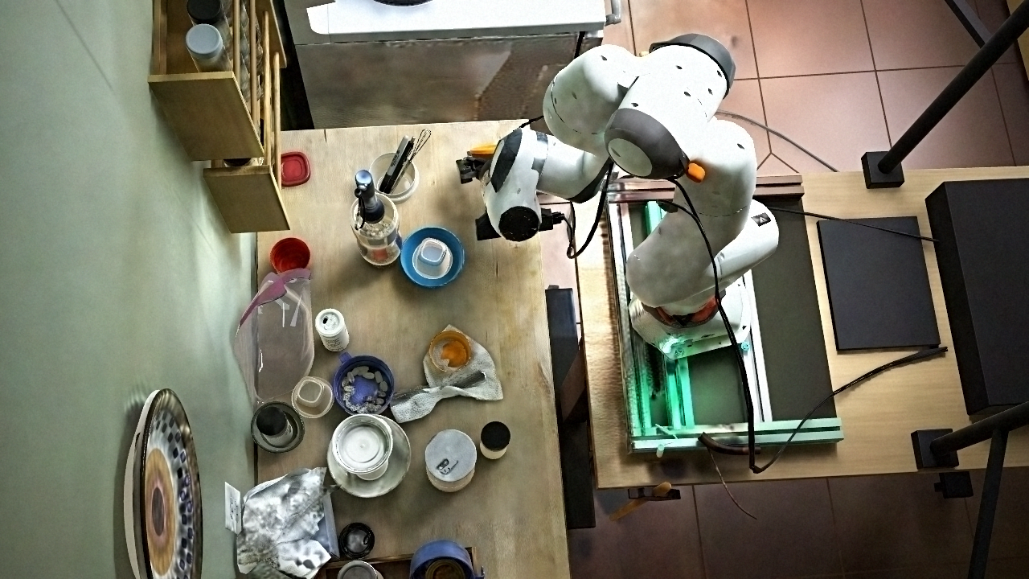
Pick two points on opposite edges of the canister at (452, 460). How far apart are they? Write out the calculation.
Actual size ≈ 8.2 cm
Opposite edges: (425, 460), (475, 460)
Size in pixels = 475 − 425 = 50 px
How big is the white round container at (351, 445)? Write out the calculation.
Actual size ≈ 9.6 cm
Opposite edges: (331, 444), (393, 444)
Size in pixels = 393 − 331 = 62 px
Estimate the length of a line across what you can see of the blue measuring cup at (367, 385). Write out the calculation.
Actual size ≈ 10.8 cm
Opposite edges: (332, 380), (393, 390)
Size in pixels = √((393 − 332)² + (390 − 380)²) = 62 px
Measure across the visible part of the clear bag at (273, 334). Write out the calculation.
Actual size ≈ 22.4 cm
Opposite edges: (273, 272), (274, 397)
Size in pixels = √((274 − 273)² + (397 − 272)²) = 125 px
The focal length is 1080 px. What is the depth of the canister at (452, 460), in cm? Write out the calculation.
Distance from the camera = focal length × actual size / size in pixels = 1080 × 8.2 / 50 = 177.1 cm
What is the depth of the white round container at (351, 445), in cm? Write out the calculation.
Distance from the camera = focal length × actual size / size in pixels = 1080 × 9.6 / 62 = 167.2 cm
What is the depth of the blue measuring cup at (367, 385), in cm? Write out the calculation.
Distance from the camera = focal length × actual size / size in pixels = 1080 × 10.8 / 62 = 188.1 cm
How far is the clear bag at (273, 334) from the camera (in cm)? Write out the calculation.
Distance from the camera = focal length × actual size / size in pixels = 1080 × 22.4 / 125 = 193.5 cm
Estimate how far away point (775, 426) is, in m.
1.960
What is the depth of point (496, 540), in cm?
186.9
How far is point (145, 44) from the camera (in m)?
1.322
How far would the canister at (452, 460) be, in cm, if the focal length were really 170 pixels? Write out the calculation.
Distance from the camera = focal length × actual size / size in pixels = 170 × 8.2 / 50 = 27.9 cm
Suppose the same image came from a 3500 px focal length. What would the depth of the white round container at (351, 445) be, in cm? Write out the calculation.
Distance from the camera = focal length × actual size / size in pixels = 3500 × 9.6 / 62 = 541.9 cm
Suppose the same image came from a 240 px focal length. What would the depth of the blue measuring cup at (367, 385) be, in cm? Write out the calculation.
Distance from the camera = focal length × actual size / size in pixels = 240 × 10.8 / 62 = 41.8 cm
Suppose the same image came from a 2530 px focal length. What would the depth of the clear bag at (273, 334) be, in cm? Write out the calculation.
Distance from the camera = focal length × actual size / size in pixels = 2530 × 22.4 / 125 = 453.4 cm
